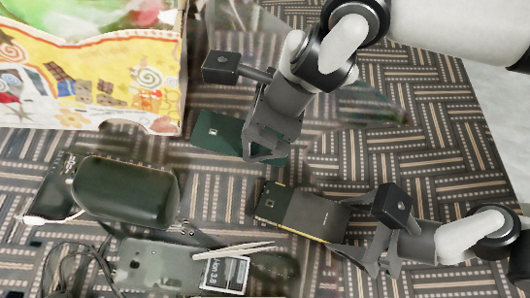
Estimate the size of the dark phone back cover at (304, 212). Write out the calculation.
Real span: about 13.6 cm
Edge pixels: (261, 197), (346, 227)
Span in pixels = sqrt((346 - 261)^2 + (227 - 197)^2) = 90 px
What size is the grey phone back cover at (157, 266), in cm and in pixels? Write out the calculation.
Real span: about 12.2 cm
Edge pixels: (116, 259), (204, 274)
Span in pixels = sqrt((204 - 116)^2 + (274 - 259)^2) = 89 px
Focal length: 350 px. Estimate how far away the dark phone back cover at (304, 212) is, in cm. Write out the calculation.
Depth = focal length * real span / span in pixels = 350 * 13.6 / 90 = 52.9 cm
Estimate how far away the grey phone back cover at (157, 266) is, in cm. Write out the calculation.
Depth = focal length * real span / span in pixels = 350 * 12.2 / 89 = 48.0 cm
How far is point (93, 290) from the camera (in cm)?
46.5
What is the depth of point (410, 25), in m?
0.310
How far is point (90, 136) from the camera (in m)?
0.573
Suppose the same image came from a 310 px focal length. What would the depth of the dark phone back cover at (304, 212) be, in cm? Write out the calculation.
Depth = focal length * real span / span in pixels = 310 * 13.6 / 90 = 46.8 cm
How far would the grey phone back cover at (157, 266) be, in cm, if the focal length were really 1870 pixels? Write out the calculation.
Depth = focal length * real span / span in pixels = 1870 * 12.2 / 89 = 256.3 cm
